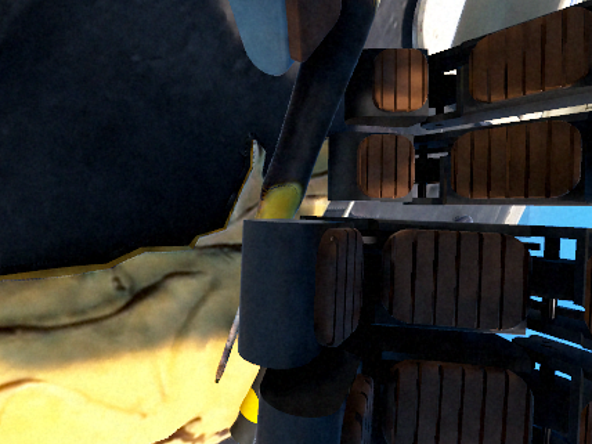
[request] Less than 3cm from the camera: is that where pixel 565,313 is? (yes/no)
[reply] No.
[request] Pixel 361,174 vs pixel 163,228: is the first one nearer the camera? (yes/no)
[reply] Yes.
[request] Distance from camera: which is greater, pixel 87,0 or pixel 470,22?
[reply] Pixel 470,22.
